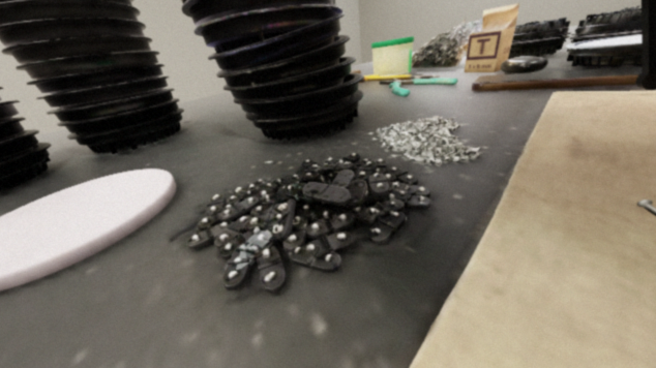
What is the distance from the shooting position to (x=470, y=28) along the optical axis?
1.668ft

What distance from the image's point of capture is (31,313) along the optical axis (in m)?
0.094

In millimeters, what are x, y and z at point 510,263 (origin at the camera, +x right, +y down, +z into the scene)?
(61, 27, 77)

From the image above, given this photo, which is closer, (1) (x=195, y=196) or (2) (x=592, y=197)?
(2) (x=592, y=197)

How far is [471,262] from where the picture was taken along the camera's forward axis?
0.080 m

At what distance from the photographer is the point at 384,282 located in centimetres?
8.5

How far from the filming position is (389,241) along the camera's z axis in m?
0.102

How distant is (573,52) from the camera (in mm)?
342

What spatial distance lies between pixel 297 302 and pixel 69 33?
0.349 metres

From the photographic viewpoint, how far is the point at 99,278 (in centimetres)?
10.6

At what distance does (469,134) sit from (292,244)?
17.5cm

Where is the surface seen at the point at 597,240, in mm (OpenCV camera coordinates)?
(94, 20, 80)

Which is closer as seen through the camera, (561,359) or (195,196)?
(561,359)

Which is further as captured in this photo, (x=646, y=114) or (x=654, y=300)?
(x=646, y=114)

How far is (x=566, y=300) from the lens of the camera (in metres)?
0.066

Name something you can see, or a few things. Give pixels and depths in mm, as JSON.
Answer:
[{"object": "flat white disc", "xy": [31, 243], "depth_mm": 122}]

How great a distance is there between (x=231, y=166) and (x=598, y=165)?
0.793ft

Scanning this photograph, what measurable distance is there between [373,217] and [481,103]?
242mm
